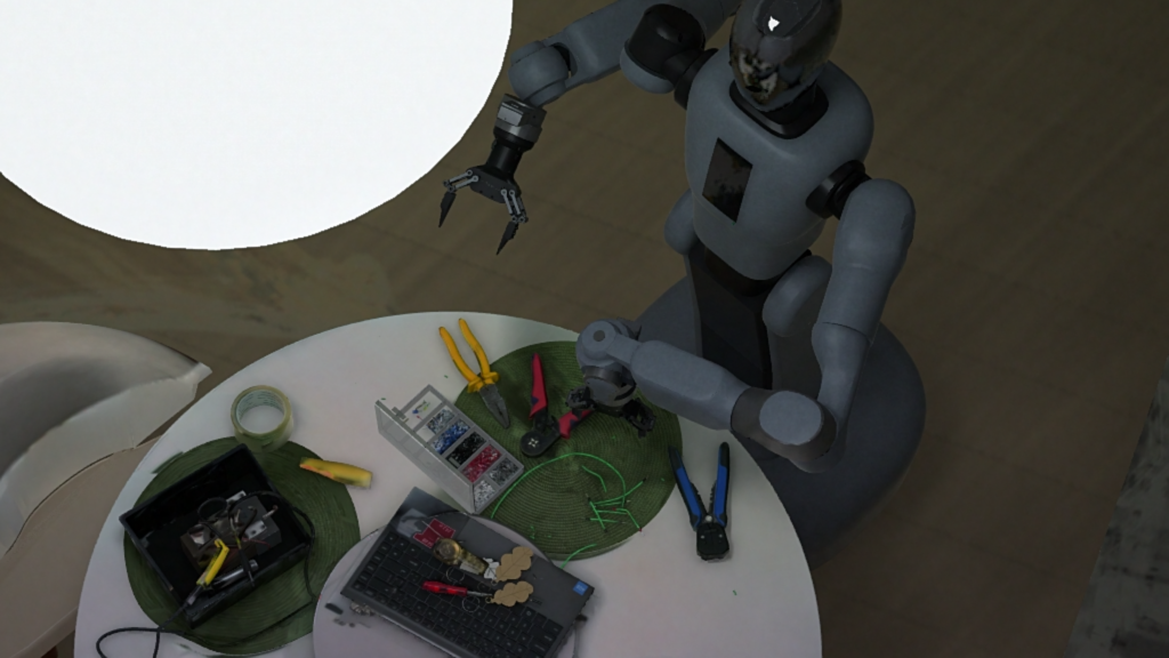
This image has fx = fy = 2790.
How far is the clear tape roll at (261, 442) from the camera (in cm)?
449.7
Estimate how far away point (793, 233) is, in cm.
422.2
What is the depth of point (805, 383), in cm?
489.5
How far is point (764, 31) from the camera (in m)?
3.860
